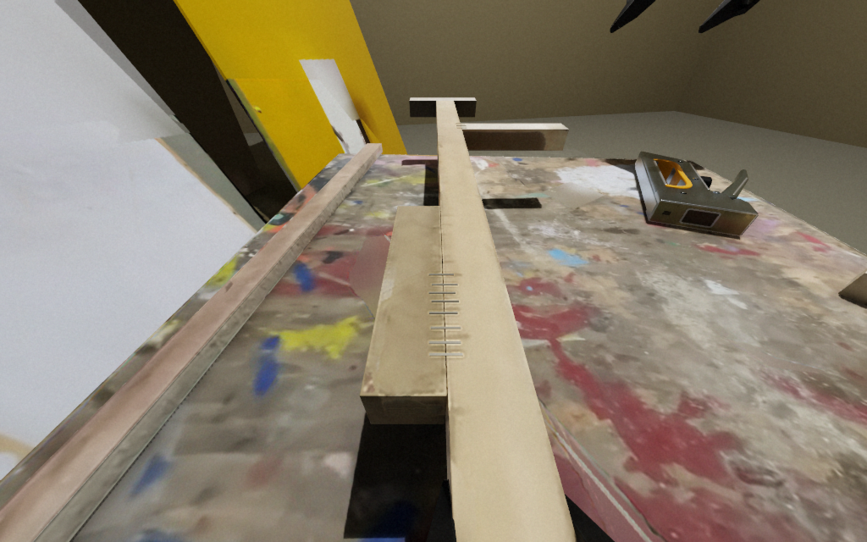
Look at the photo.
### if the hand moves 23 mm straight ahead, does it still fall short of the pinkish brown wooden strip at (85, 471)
yes

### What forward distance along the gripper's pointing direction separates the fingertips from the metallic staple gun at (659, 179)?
242 mm

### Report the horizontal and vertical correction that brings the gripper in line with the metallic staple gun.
right 238 mm, up 151 mm

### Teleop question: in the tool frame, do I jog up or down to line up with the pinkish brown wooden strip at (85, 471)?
down

